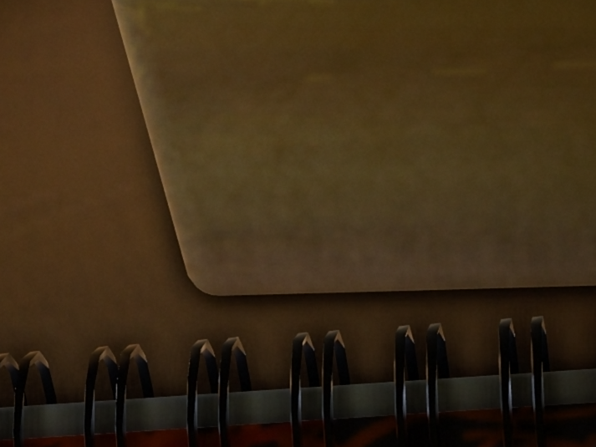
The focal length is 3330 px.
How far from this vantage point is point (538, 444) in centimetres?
26.5

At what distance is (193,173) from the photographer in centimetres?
27.3

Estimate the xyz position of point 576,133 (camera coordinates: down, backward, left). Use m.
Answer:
(-0.007, -0.264, -0.022)

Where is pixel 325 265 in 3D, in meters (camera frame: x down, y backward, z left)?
(0.004, -0.285, -0.002)

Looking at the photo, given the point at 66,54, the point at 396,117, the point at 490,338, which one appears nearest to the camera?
the point at 396,117

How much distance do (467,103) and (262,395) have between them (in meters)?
0.03

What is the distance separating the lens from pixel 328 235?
280 mm

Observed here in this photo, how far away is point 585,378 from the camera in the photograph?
27.1 cm

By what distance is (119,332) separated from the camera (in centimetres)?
29.1

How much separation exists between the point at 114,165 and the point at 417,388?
43 millimetres

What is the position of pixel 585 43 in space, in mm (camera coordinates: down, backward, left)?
(-14, -253, -22)

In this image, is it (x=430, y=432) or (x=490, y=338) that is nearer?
(x=430, y=432)

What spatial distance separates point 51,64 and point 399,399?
0.06 metres

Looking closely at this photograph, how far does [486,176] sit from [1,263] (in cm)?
5.0

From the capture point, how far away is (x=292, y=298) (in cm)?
29.1

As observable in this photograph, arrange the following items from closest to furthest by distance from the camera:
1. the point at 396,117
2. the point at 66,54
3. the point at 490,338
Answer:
1. the point at 396,117
2. the point at 490,338
3. the point at 66,54

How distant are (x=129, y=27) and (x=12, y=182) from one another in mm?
49

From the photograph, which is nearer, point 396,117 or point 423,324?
point 396,117

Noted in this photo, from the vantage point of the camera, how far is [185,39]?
25.5 centimetres

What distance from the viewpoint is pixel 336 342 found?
0.28 m

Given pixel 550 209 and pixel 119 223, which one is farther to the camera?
pixel 119 223

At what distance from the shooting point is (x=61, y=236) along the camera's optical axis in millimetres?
297
